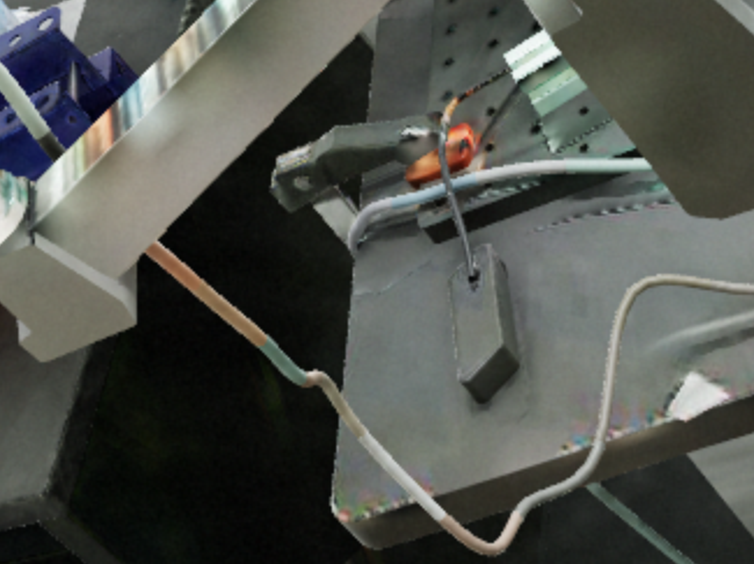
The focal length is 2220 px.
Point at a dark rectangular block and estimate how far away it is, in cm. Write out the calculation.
Location: (483, 353)
Endpoints: (452, 327), (514, 320)
Span in the image = √((514 − 452)² + (327 − 320)²) = 62 px
Actual span ≈ 2.8 cm
Distance from the camera = focal length × actual span ÷ span in the image = 2220 × 2.8 ÷ 62 = 100.3 cm
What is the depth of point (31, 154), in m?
1.251
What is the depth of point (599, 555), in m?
1.653
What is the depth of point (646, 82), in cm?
60.9
